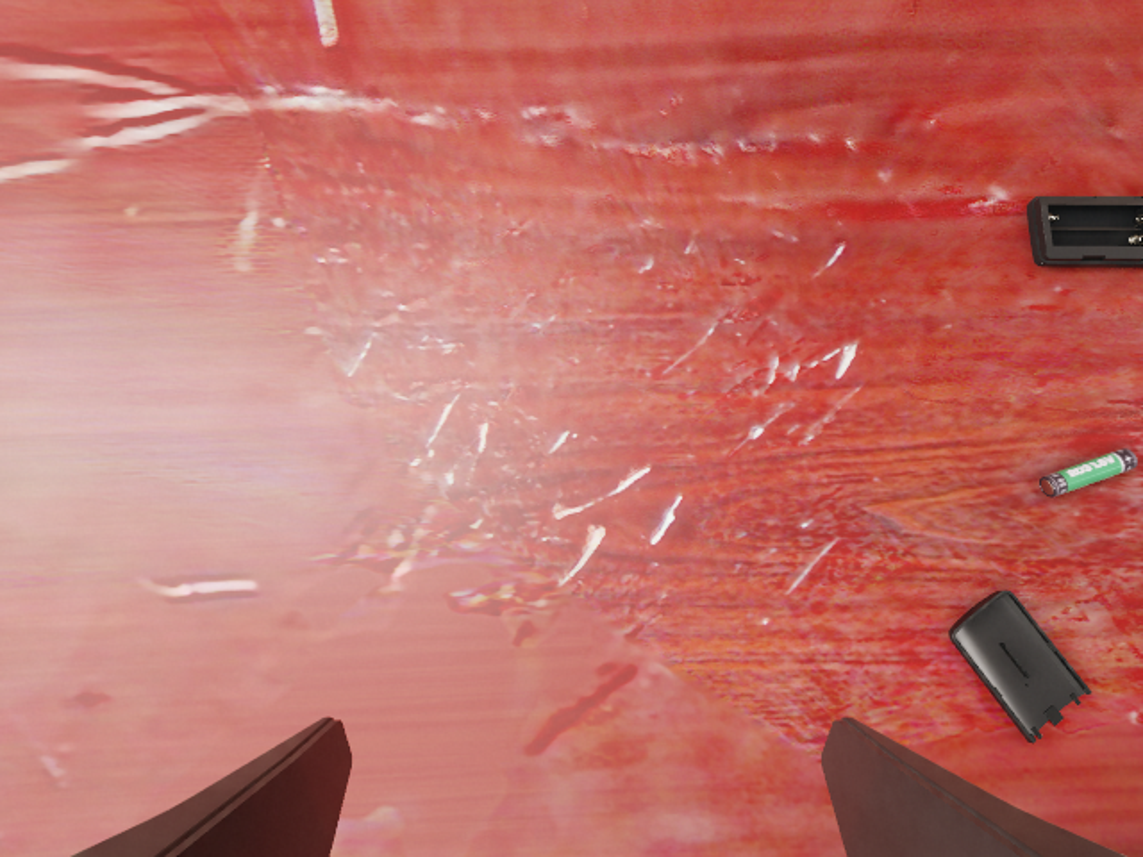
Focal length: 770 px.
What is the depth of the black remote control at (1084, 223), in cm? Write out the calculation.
Physical size ≈ 3.6 cm
Edge pixels: (1084, 196), (1084, 267)
Size in the image = 267 - 196 = 71 px
Distance = focal length * physical size / size in the image = 770 * 3.6 / 71 = 39.0 cm
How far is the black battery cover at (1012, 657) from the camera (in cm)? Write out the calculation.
Physical size ≈ 6.2 cm
Edge pixels: (972, 607), (1062, 720)
Size in the image = sqrt((1062 - 972)^2 + (720 - 607)^2) = 144 px
Distance = focal length * physical size / size in the image = 770 * 6.2 / 144 = 33.2 cm
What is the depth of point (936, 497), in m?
0.362
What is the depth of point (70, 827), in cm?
32.5
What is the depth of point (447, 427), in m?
0.363
